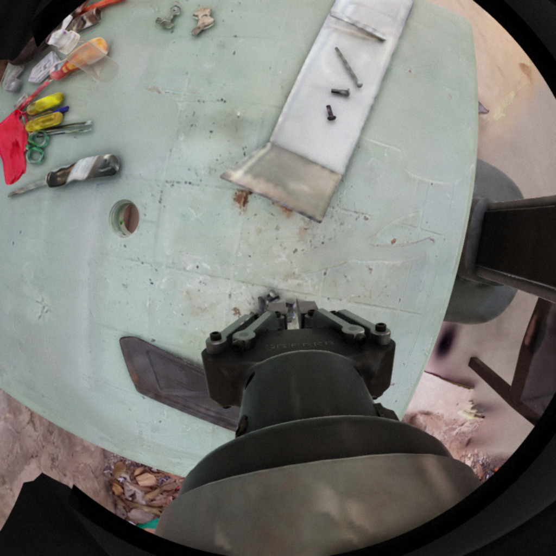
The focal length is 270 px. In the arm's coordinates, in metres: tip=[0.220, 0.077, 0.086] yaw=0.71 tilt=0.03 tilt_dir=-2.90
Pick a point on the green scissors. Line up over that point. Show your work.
Green scissors: at (46, 141)
Spot straight below the gripper: (289, 287)
Error right in the image ≈ -0.327 m
Error up in the image ≈ 0.219 m
Image right, in the arm's axes = (cos(yaw), sin(yaw)) = (cos(0.71), sin(0.71)) = (0.758, 0.652)
Image up, in the arm's axes = (-sin(yaw), cos(yaw)) = (-0.652, 0.758)
Move = error right * image right + error up * image up = -0.327 * (0.758, 0.652) + 0.219 * (-0.652, 0.758) = (-0.391, -0.047) m
New position = tip + move = (0.220, 0.077) + (-0.391, -0.047) = (-0.171, 0.030) m
Length of the move = sqrt((-0.391)^2 + (-0.047)^2) = 0.394 m
Already lined up (within 0.02 m)? 0.394 >= 0.02, so no
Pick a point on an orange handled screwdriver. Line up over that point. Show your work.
Orange handled screwdriver: at (58, 71)
Spot straight below the gripper: (289, 287)
Error right in the image ≈ -0.305 m
Error up in the image ≈ 0.322 m
Image right, in the arm's axes = (cos(yaw), sin(yaw)) = (cos(0.71), sin(0.71)) = (0.758, 0.652)
Image up, in the arm's axes = (-sin(yaw), cos(yaw)) = (-0.652, 0.758)
Move = error right * image right + error up * image up = -0.305 * (0.758, 0.652) + 0.322 * (-0.652, 0.758) = (-0.441, 0.045) m
New position = tip + move = (0.220, 0.077) + (-0.441, 0.045) = (-0.221, 0.122) m
Length of the move = sqrt((-0.441)^2 + 0.045^2) = 0.443 m
Already lined up (within 0.02 m)? 0.443 >= 0.02, so no
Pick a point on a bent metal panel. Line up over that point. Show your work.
Bent metal panel: at (285, 176)
Spot straight below the gripper: (289, 287)
Error right in the image ≈ 0.000 m
Error up in the image ≈ 0.109 m
Image right, in the arm's axes = (cos(yaw), sin(yaw)) = (cos(0.71), sin(0.71)) = (0.758, 0.652)
Image up, in the arm's axes = (-sin(yaw), cos(yaw)) = (-0.652, 0.758)
Move = error right * image right + error up * image up = 0.000 * (0.758, 0.652) + 0.109 * (-0.652, 0.758) = (-0.071, 0.083) m
New position = tip + move = (0.220, 0.077) + (-0.071, 0.083) = (0.149, 0.160) m
Length of the move = sqrt((-0.071)^2 + 0.083^2) = 0.109 m
Already lined up (within 0.02 m)? 0.109 >= 0.02, so no
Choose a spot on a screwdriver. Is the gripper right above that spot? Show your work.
Screwdriver: at (94, 168)
Spot straight below the gripper: (289, 287)
Error right in the image ≈ -0.216 m
Error up in the image ≈ 0.152 m
Image right, in the arm's axes = (cos(yaw), sin(yaw)) = (cos(0.71), sin(0.71)) = (0.758, 0.652)
Image up, in the arm's axes = (-sin(yaw), cos(yaw)) = (-0.652, 0.758)
Move = error right * image right + error up * image up = -0.216 * (0.758, 0.652) + 0.152 * (-0.652, 0.758) = (-0.263, -0.026) m
New position = tip + move = (0.220, 0.077) + (-0.263, -0.026) = (-0.043, 0.051) m
Length of the move = sqrt((-0.263)^2 + (-0.026)^2) = 0.264 m
Lined up (within 0.02 m)? 0.264 >= 0.02, so no
